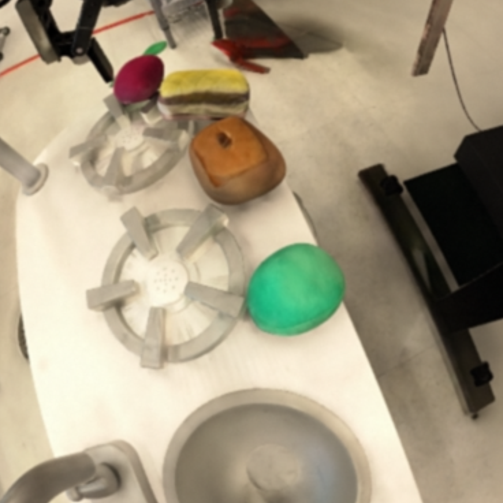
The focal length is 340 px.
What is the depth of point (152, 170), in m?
0.294
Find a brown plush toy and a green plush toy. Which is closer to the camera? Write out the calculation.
Brown plush toy: at (233, 145), depth ~ 23.5 cm
Green plush toy: at (282, 291), depth ~ 20.6 cm
Depths: 20.6 < 23.5
Answer: green plush toy
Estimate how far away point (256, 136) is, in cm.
24.2
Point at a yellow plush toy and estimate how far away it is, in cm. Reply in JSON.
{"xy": [186, 103], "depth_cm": 27.0}
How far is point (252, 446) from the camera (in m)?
0.294
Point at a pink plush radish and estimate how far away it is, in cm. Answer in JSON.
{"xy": [134, 73], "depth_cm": 27.2}
